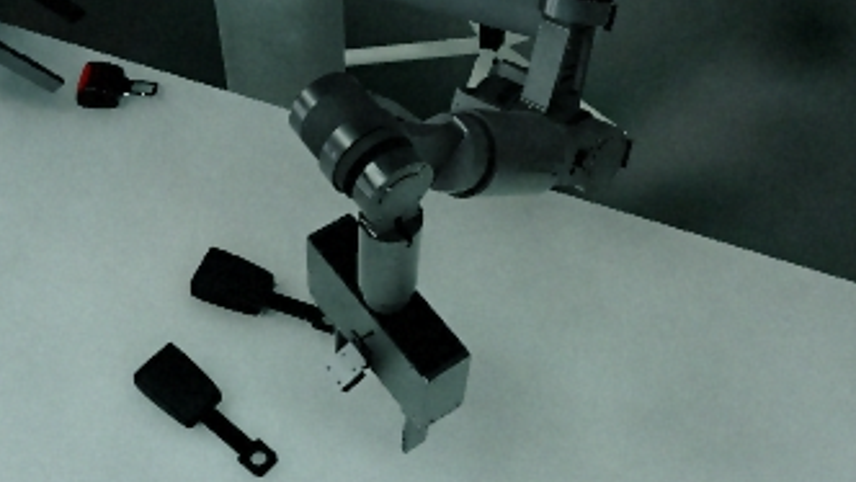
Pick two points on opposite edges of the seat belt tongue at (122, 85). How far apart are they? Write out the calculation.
Physical span ≈ 8.8 cm
Endpoints: (77, 85), (159, 85)
Span in the image = 159 − 77 = 82 px
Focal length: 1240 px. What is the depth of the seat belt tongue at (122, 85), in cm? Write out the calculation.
Distance from the camera = focal length × physical span / span in the image = 1240 × 8.8 / 82 = 133.1 cm
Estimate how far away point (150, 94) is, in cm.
138.8
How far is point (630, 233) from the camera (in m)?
1.338
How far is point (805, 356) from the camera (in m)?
1.262
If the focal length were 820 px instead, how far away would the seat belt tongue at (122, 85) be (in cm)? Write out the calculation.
Distance from the camera = focal length × physical span / span in the image = 820 × 8.8 / 82 = 88.0 cm
